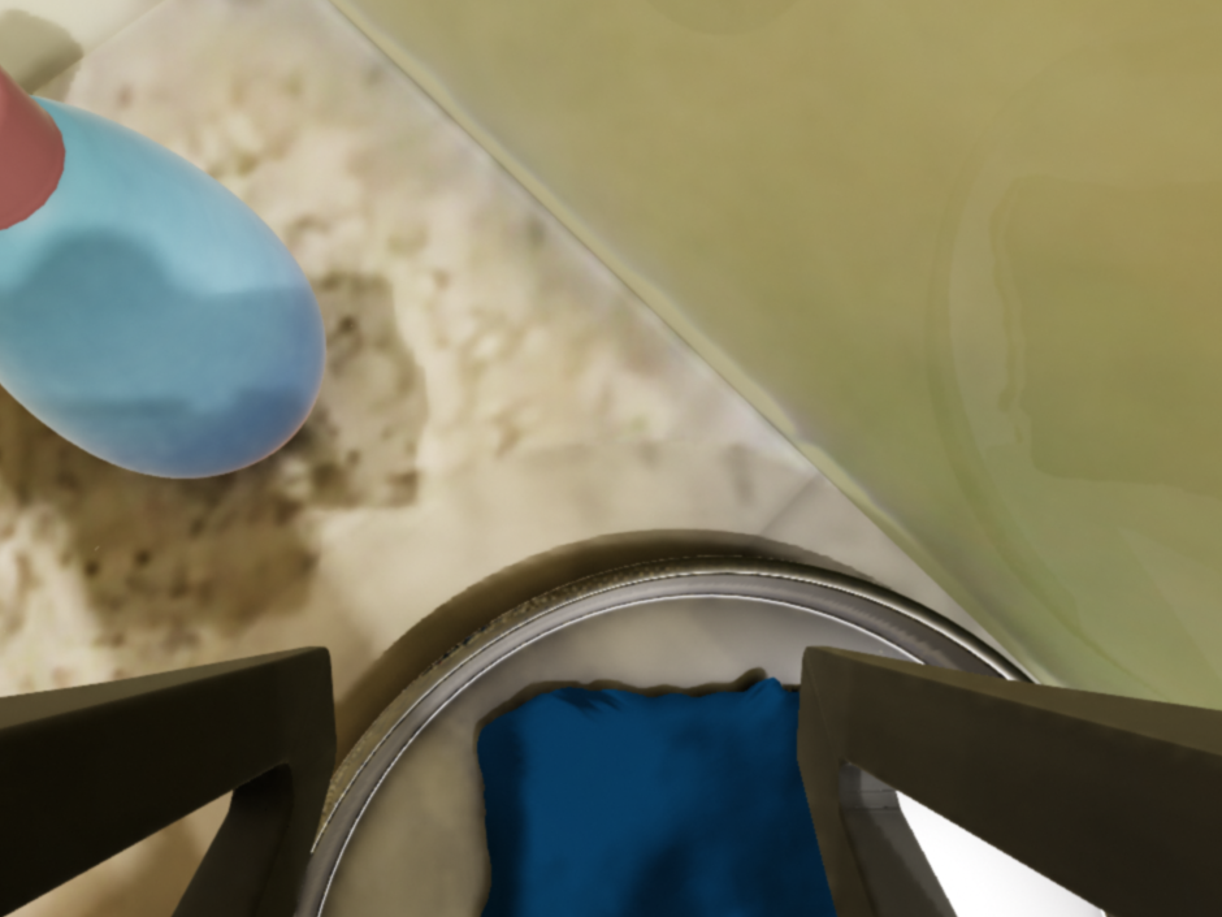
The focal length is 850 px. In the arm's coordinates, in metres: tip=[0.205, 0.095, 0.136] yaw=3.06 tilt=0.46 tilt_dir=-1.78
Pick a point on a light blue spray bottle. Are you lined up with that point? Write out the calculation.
Light blue spray bottle: at (152, 366)
Going straight down, the gripper lands at: (538, 664)
Offset right in the picture ≈ -0.091 m
Offset up in the picture ≈ 0.069 m
Picture right, in the arm's axes = (cos(yaw), sin(yaw)) = (cos(3.06), sin(3.06)) = (-0.997, 0.082)
Picture up, in the arm's axes = (-sin(yaw), cos(yaw)) = (-0.082, -0.997)
Move = offset right * picture right + offset up * picture up = -0.091 * (-0.997, 0.082) + 0.069 * (-0.082, -0.997) = (0.085, -0.076) m
Goal = tip + move = (0.205, 0.095) + (0.085, -0.076) = (0.290, 0.019) m
Distance to move = sqrt(0.085^2 + (-0.076)^2) = 0.114 m
Lined up (within 0.02 m)? 0.114 >= 0.02, so no
